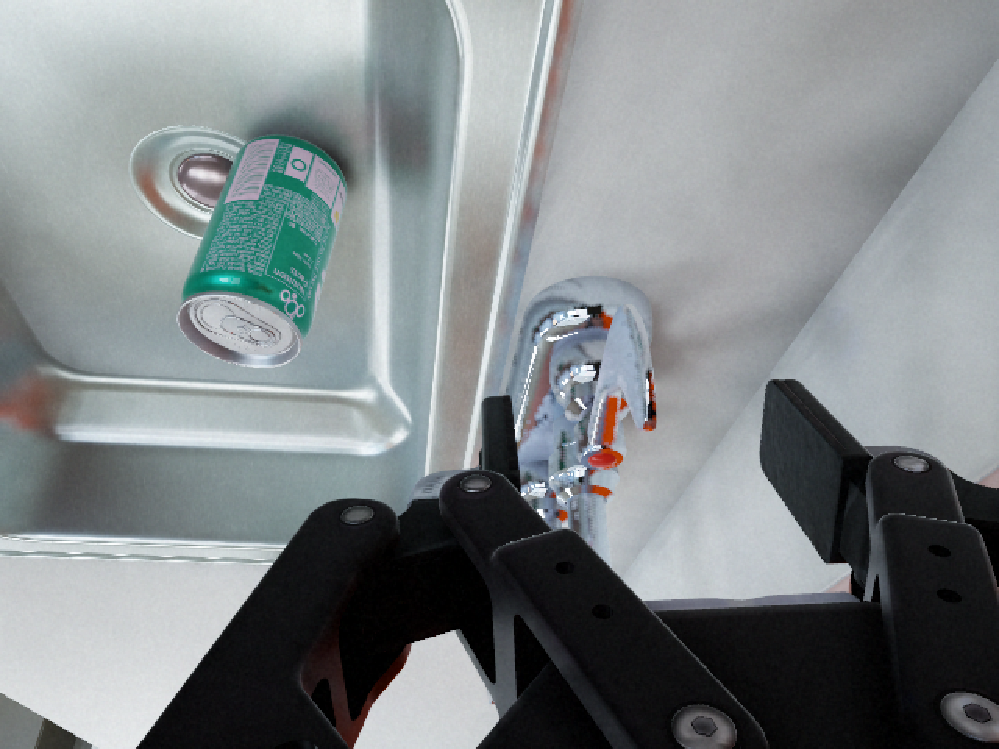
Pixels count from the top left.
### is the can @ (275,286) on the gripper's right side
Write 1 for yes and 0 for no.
0

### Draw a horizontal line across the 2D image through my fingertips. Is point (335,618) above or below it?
below

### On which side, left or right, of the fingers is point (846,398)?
right

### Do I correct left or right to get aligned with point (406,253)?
left

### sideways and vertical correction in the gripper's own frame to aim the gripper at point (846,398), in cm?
right: 10.5 cm, down: 4.6 cm

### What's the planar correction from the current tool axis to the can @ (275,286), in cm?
left: 12.2 cm, down: 1.4 cm

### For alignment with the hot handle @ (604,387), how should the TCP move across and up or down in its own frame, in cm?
right: 0.5 cm, down: 2.3 cm

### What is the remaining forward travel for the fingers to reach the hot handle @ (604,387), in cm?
7.2 cm

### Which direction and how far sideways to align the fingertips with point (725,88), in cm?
right: 4.0 cm

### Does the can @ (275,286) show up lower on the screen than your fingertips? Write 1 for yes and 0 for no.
0

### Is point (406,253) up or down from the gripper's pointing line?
down

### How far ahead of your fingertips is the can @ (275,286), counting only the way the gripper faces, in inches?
6.4 in

